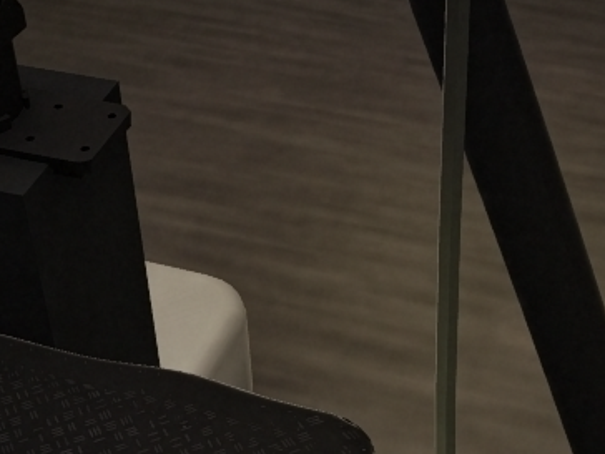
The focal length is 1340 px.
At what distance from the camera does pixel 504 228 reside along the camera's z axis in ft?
1.075

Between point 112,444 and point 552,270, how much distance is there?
39.4 centimetres

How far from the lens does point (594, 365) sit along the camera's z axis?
0.347m

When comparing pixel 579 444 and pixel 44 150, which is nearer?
pixel 579 444

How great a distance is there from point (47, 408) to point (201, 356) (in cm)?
78.2

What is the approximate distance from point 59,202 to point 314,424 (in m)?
0.298

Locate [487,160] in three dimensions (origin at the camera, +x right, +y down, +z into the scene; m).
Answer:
(0.044, -0.016, 0.317)

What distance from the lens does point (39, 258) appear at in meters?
0.885

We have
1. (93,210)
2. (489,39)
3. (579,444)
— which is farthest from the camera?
(93,210)

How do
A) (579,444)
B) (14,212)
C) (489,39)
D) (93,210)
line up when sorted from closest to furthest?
(489,39), (579,444), (14,212), (93,210)

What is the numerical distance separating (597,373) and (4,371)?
44.8 cm

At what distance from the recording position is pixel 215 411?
2.281 feet

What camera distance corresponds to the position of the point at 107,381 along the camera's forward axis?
72.0 centimetres

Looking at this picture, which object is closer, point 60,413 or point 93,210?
point 60,413

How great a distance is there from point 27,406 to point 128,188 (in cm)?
32.4

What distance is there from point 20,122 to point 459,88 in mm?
742

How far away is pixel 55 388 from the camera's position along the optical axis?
713 mm

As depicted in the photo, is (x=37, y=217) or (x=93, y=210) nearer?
(x=37, y=217)

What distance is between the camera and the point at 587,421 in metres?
0.356

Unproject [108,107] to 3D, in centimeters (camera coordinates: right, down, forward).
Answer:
(-13.1, -8.1, 91.5)

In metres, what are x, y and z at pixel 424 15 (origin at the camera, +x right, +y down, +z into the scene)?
(0.027, -0.047, 0.299)

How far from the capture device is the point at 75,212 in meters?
0.924

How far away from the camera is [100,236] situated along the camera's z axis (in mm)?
969
